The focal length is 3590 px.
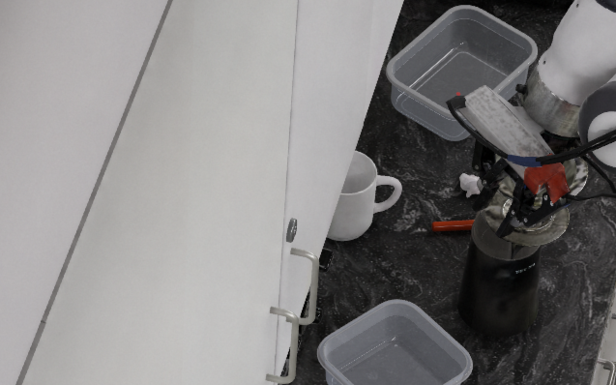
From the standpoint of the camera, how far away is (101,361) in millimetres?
2646

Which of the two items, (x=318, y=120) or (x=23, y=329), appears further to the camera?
(x=318, y=120)

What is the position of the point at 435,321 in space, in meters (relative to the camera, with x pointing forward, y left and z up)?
(4.348, -0.155, -0.156)

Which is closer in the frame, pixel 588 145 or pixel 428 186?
pixel 588 145

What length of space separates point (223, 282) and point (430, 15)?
62.77 inches

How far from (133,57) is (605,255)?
6.442ft

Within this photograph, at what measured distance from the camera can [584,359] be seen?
4.318 metres

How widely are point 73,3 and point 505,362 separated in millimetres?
2073

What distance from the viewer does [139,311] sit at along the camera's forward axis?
2.766m

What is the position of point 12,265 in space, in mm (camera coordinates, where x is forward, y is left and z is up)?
(2281, 188, -46)

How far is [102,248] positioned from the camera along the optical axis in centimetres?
256.0

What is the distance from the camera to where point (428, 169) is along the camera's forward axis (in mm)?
4522

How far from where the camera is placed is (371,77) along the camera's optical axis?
3.923 metres

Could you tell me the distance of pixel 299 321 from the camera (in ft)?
11.901

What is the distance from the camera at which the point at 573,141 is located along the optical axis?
394.4cm

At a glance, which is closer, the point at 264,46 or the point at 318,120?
the point at 264,46

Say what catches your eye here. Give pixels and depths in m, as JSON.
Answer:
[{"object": "black cylindrical container", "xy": [494, 295], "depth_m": 4.285}]

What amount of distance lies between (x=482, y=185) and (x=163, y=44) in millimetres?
1459
